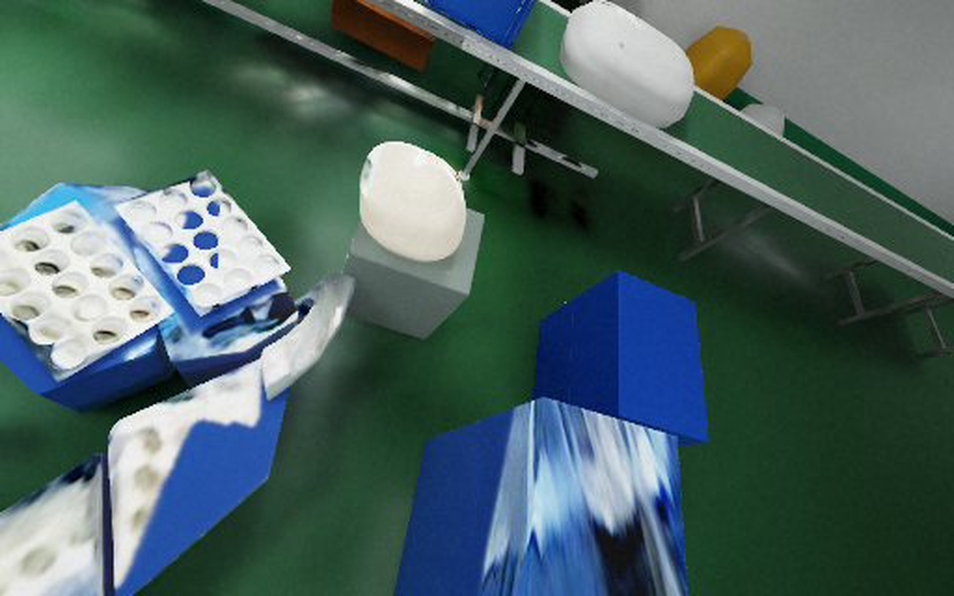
> Hey, how wide's the tray at (235, 267) (m)?
0.30 m
> How long is it, the tray at (235, 267) (m)?
0.45 m
> Which one is closer to the lens, the crate at (187, 444) or the tray at (235, 267), in this image?
the crate
